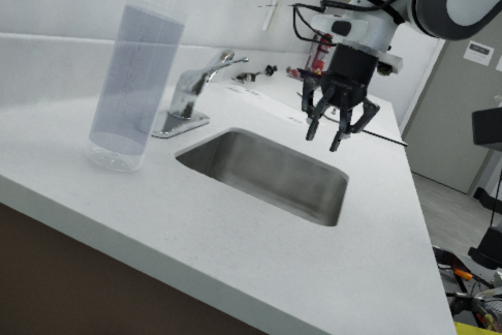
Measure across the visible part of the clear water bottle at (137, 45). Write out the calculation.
Physical size ≈ 7.1 cm
Endpoints: (115, 38), (175, 57)
Size in pixels = √((175 − 115)² + (57 − 38)²) = 63 px
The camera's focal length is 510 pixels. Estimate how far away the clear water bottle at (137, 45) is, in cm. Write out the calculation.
Distance from the camera = focal length × physical size ÷ size in pixels = 510 × 7.1 ÷ 63 = 57.5 cm
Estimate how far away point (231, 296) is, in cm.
47.0
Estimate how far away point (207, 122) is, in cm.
100.9
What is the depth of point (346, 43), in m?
0.82
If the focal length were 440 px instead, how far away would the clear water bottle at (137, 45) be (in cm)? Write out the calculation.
Distance from the camera = focal length × physical size ÷ size in pixels = 440 × 7.1 ÷ 63 = 49.6 cm
